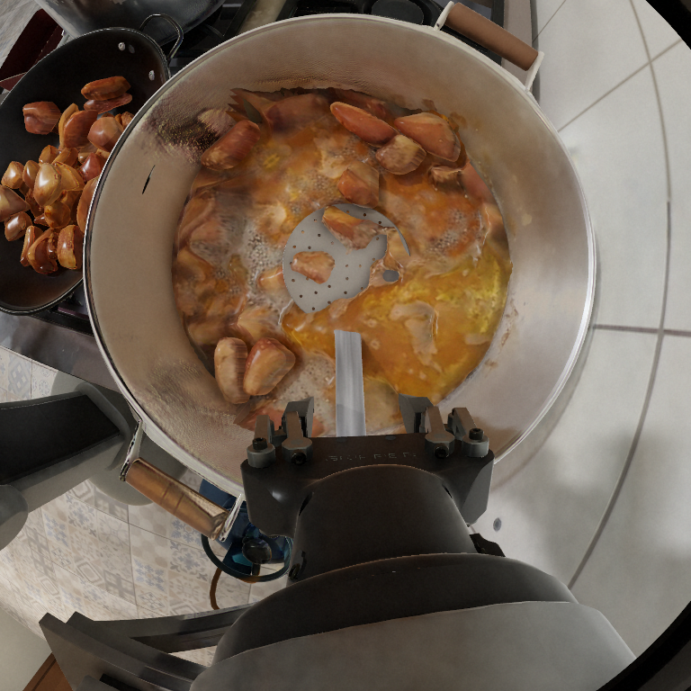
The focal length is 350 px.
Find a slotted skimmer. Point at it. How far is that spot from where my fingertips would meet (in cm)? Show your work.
Where the fingertips would meet: pixel (355, 399), depth ≈ 23.5 cm
Slotted skimmer: pixel (310, 230), depth ≈ 29.7 cm
Ahead = object depth - fingertip depth = 29.7 - 23.5 = 6.2 cm
Right of the fingertips ≈ -3.7 cm
Down from the fingertips ≈ -13.7 cm
Total distance = sqrt(ahead^2 + right^2 + down^2) = sqrt(6.2^2 + (-3.7)^2 + (-13.7)^2) = 15.5 cm
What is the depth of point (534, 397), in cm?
23.1
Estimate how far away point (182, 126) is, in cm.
23.5
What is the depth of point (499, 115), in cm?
23.1
